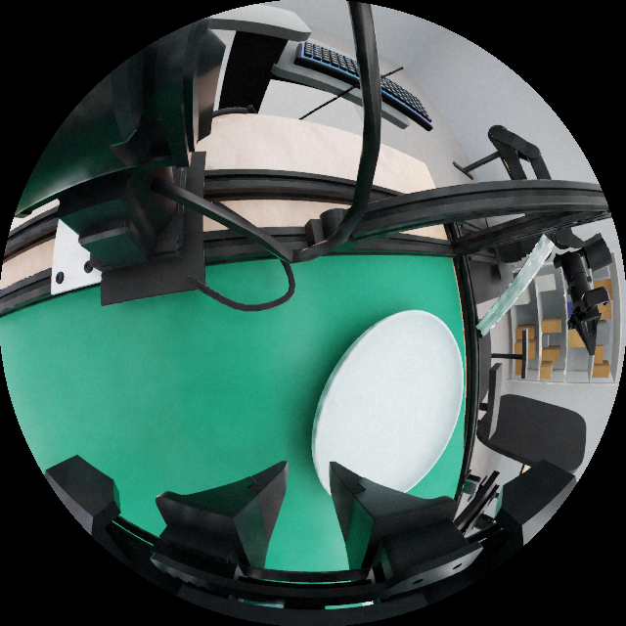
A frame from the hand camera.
**Question:** quick q: the white plate @ column 391, row 393 under 0.3 metres from the cam? Yes or no?
**Answer:** Yes.

**Question:** Figure out whether the surface at column 405, row 321 or the keyboard @ column 348, row 73 is nearer the camera.
**Answer:** The surface at column 405, row 321.

**Question:** camera distance: the surface at column 199, row 366 less than the surface at column 294, row 404? Yes or no?
**Answer:** Yes.

**Question:** The surface at column 199, row 366 from the white plate @ column 391, row 393, distance, in metres?
**Answer:** Roughly 0.170 metres.

**Question:** What's the distance between the keyboard @ column 348, row 73 and the surface at column 270, row 304, in metres?
**Answer:** Roughly 0.495 metres.

**Question:** Report the depth value at the surface at column 270, row 304. Answer in metres.
**Answer:** Roughly 0.131 metres.

**Question:** Compute the norm of the vector from the surface at column 405, row 321 to the surface at column 475, row 225. Answer in metres.
**Answer:** Roughly 0.297 metres.

**Question:** In this picture, how far from the camera is the surface at column 274, row 220, in metres?
**Answer:** Roughly 0.164 metres.

